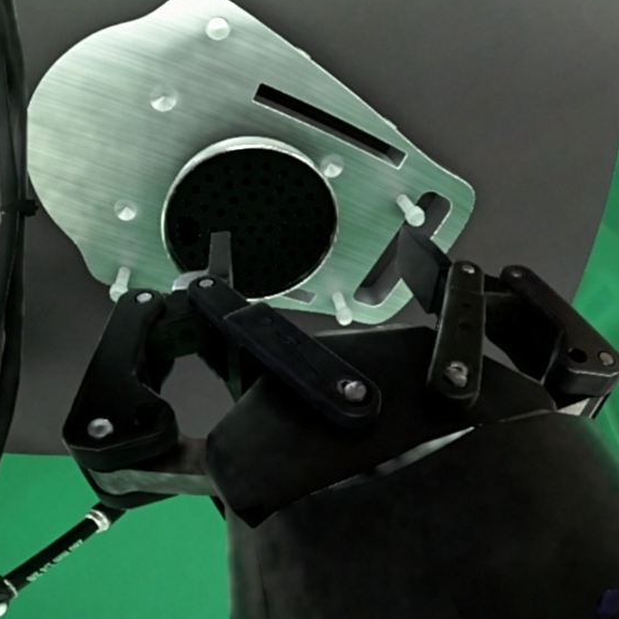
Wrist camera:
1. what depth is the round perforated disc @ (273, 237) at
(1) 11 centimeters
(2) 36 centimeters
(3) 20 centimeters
(3) 20 centimeters
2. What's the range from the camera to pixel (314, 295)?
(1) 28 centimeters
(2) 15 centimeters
(1) 28 centimeters
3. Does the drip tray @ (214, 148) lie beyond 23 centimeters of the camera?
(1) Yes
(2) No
(2) No
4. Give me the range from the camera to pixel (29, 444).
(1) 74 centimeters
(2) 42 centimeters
(2) 42 centimeters
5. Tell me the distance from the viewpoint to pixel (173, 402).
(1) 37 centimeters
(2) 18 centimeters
(1) 37 centimeters
